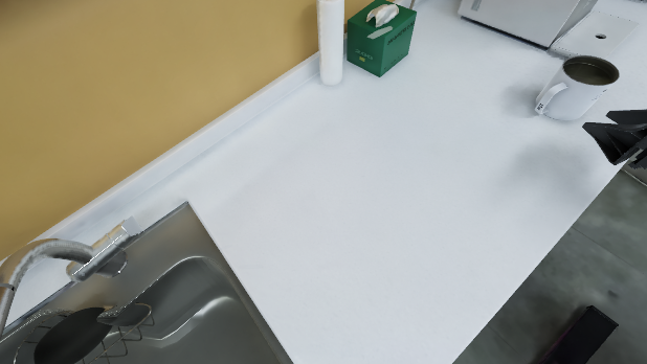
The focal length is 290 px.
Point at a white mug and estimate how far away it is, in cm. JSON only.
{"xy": [559, 99], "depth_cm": 56.2}
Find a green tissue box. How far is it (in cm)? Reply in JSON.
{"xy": [383, 39], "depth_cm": 65.1}
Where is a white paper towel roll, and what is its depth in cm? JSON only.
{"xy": [328, 57], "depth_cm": 67.7}
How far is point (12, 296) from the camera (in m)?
0.353
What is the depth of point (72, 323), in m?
0.510
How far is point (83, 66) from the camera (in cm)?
45.4
